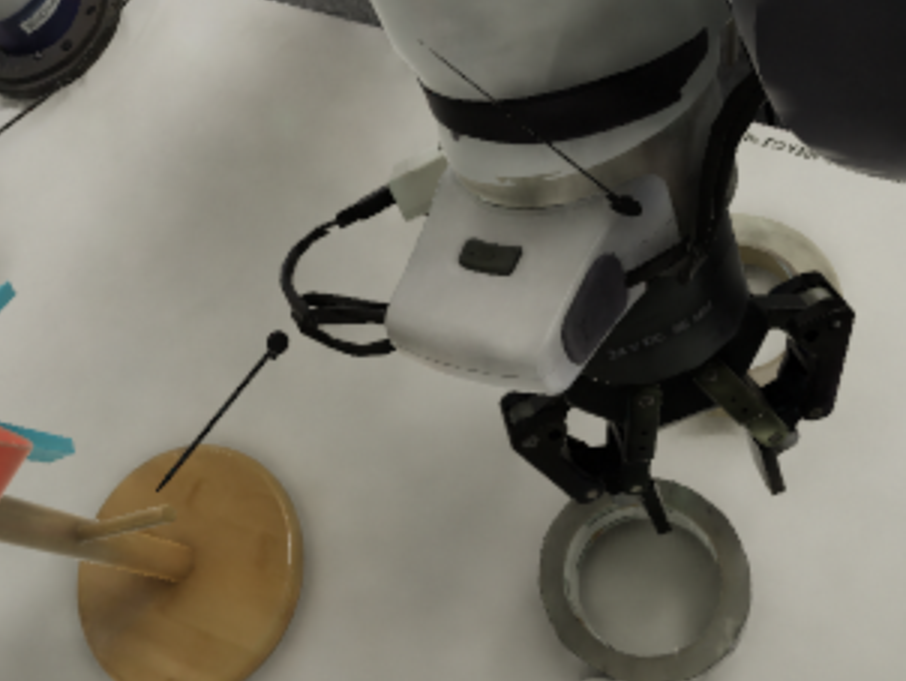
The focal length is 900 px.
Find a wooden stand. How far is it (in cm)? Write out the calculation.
Location: (181, 571)
Opposite edges: (81, 632), (254, 459)
Span in the image = √((254 - 81)² + (632 - 459)²) = 245 px
Physical span ≈ 15.9 cm
Depth = focal length × physical span / span in the image = 900 × 15.9 / 245 = 58.4 cm
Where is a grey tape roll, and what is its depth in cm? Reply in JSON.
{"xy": [565, 550], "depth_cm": 46.5}
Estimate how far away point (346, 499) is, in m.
0.57
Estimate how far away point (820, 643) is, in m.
0.45
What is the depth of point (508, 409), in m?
0.38
